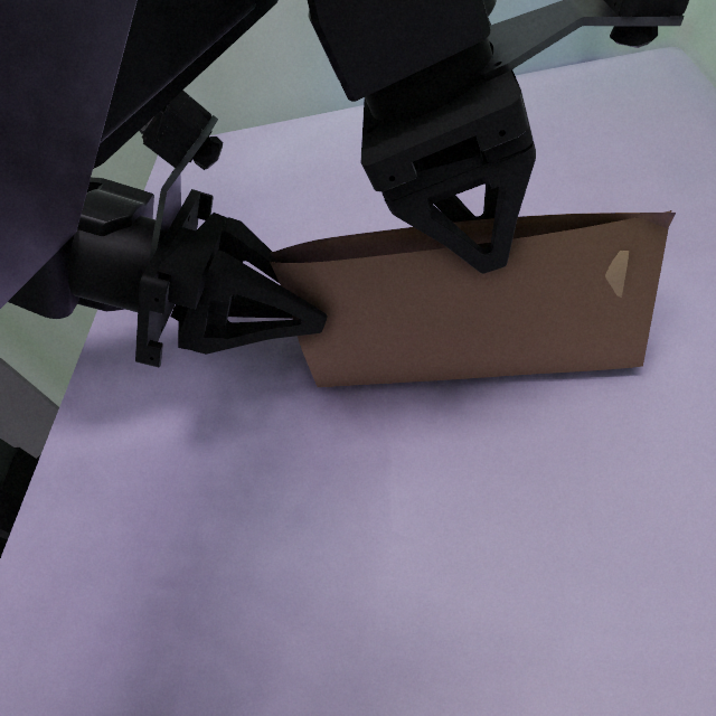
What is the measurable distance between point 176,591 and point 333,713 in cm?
11.7

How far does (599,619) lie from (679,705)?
0.04 metres

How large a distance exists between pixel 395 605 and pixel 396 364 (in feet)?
0.49

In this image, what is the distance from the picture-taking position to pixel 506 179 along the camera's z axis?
0.776 feet

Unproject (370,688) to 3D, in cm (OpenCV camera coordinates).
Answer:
(0.7, 16.8, 27.4)

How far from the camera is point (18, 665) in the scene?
0.32 m

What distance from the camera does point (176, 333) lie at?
1.500 feet

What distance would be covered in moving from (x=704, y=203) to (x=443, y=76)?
325 mm

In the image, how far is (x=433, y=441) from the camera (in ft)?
1.15

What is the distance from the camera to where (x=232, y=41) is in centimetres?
18.8

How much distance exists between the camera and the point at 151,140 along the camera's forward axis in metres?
0.26

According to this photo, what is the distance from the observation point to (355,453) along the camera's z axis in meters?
0.36

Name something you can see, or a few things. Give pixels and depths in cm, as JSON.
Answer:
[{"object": "brown paper envelope", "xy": [558, 269], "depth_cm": 29.7}]

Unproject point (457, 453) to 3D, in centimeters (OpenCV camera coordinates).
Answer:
(6.3, 6.1, 34.2)

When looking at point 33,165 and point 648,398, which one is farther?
point 648,398

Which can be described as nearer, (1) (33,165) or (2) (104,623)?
(1) (33,165)

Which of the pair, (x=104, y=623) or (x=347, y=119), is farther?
(x=347, y=119)

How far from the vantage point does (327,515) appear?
33.4 cm
